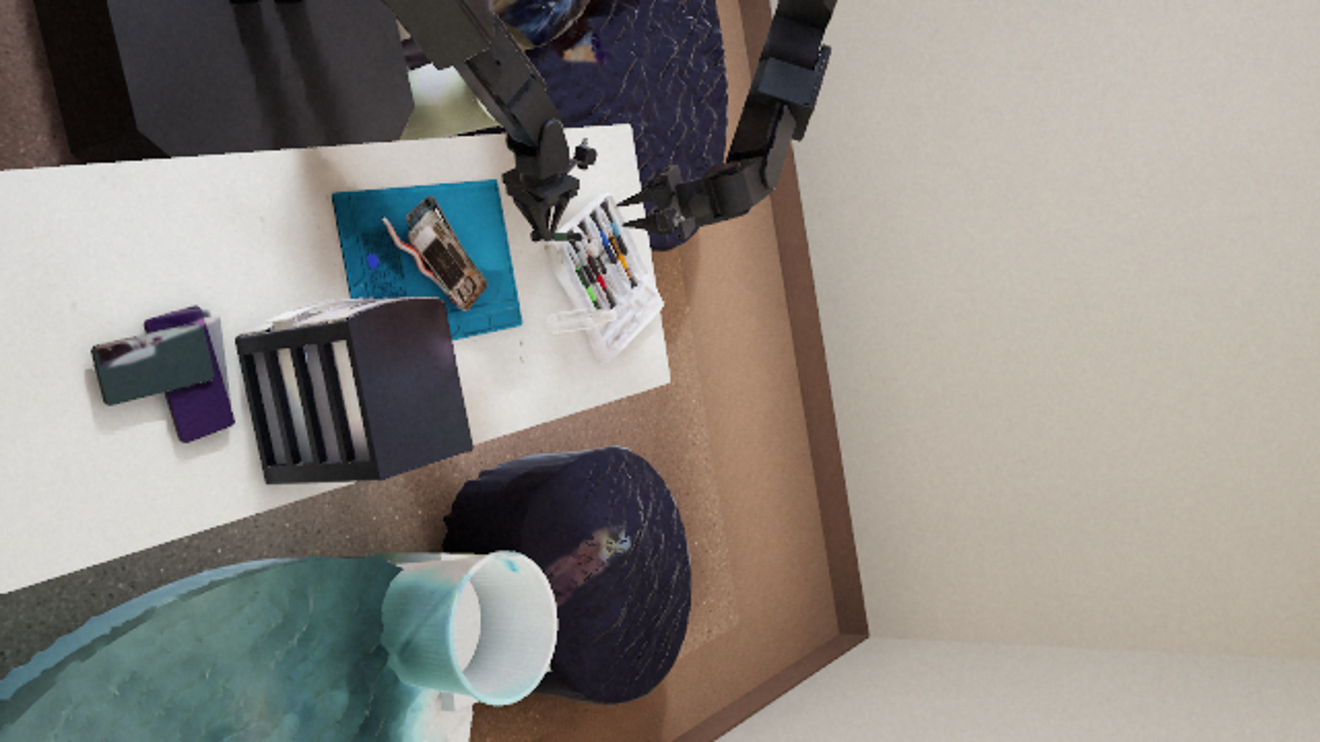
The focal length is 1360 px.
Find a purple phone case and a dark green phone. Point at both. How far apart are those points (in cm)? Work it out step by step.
Purple phone case: pixel (184, 405), depth ≈ 163.6 cm
Dark green phone: pixel (151, 365), depth ≈ 159.8 cm
Gap across the image ≈ 5.4 cm
Depth gap = 163.6 − 159.8 = 3.8 cm
Total distance = √(gap across the image² + depth gap²) = √(5.4² + 3.8²) = 6.6 cm
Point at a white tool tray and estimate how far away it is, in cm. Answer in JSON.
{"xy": [617, 336], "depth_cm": 228.1}
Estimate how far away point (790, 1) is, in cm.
206.5
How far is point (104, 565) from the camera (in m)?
2.328
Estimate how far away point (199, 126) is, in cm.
226.1
